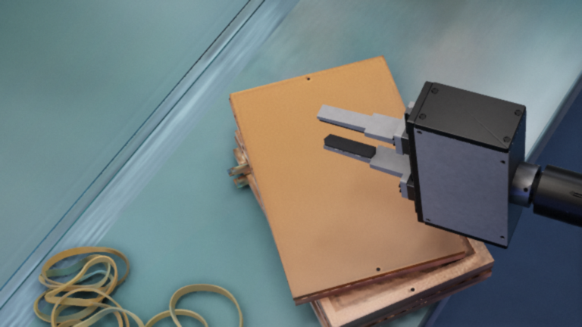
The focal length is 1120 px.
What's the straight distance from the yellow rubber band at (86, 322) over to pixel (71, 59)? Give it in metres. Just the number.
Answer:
0.35
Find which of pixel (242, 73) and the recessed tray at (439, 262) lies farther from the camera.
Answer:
pixel (242, 73)
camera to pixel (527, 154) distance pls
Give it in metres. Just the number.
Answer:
1.19
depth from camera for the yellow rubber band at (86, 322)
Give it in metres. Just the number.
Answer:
1.08
